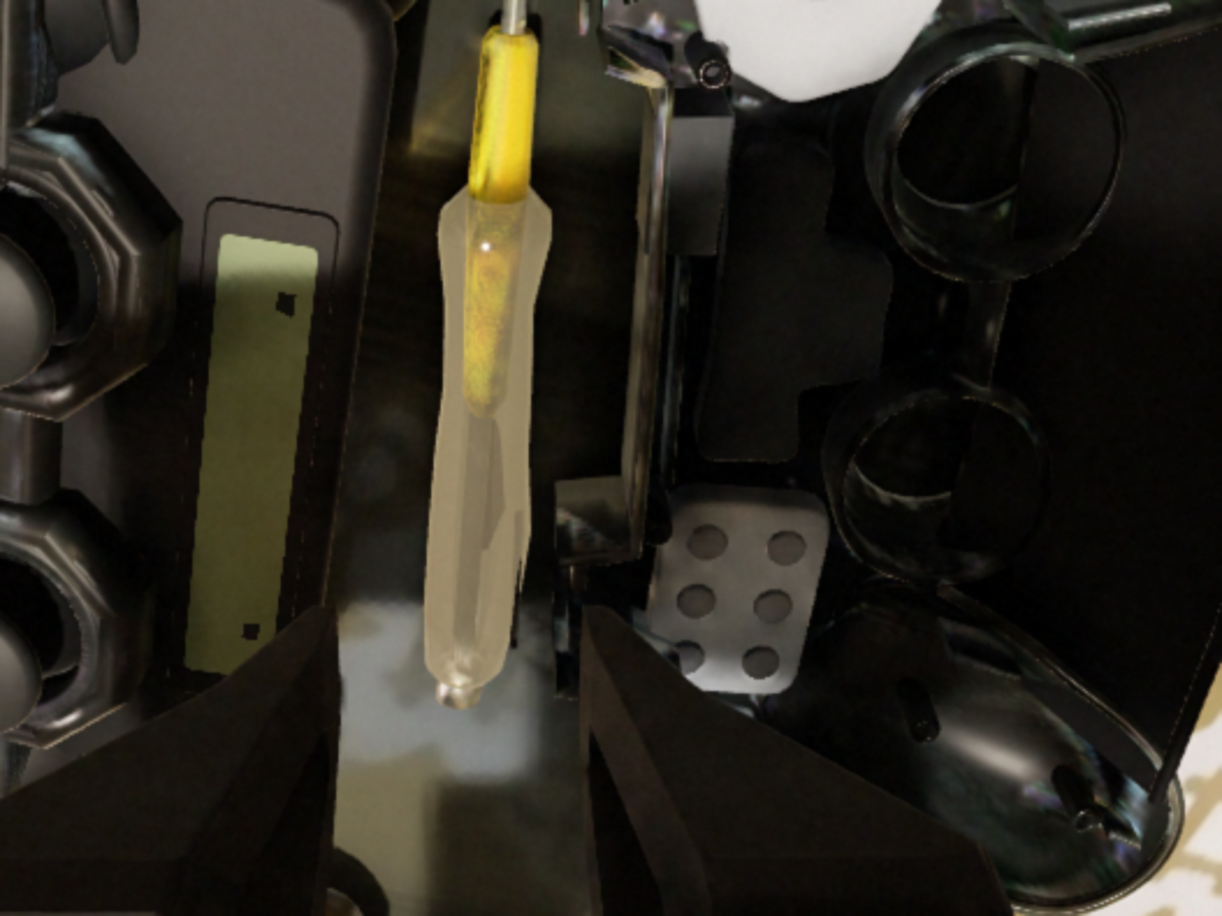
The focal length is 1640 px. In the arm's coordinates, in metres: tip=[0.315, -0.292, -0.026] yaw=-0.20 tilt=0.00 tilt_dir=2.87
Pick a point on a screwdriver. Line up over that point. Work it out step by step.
Screwdriver: pixel (471, 469)
Going straight down, the gripper lands at: (464, 444)
Gap right in the picture ≈ 0.001 m
Gap up in the picture ≈ -0.003 m
Picture right, in the arm's axes = (cos(yaw), sin(yaw)) = (cos(-0.20), sin(-0.20)) = (0.980, -0.199)
Picture up, in the arm's axes = (-sin(yaw), cos(yaw)) = (0.199, 0.980)
Move = gap right × picture right + gap up × picture up = 0.001 × (0.980, -0.199) + (-0.003) × (0.199, 0.980) = (0.000, -0.003) m
Goal = tip + move = (0.315, -0.292) + (0.000, -0.003) = (0.315, -0.295) m
Distance to move = √(0.000² + (-0.003)²) = 0.003 m
Already lined up (within 0.02 m)? 0.003 < 0.02, so yes
